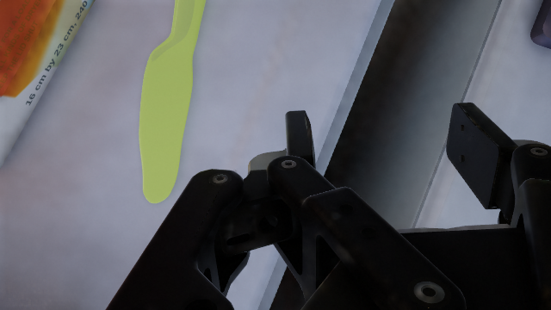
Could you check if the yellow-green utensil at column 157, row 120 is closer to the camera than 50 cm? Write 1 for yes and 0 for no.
1
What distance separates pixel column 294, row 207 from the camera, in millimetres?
It's about 111 mm away.
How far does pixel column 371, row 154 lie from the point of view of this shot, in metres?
The depth is 0.443 m.
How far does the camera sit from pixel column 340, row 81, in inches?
It's about 9.4 in away.
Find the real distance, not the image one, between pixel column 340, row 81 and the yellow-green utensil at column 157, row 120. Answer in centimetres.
My estimate is 9.6 cm.
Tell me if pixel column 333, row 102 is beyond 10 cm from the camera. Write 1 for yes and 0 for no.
1
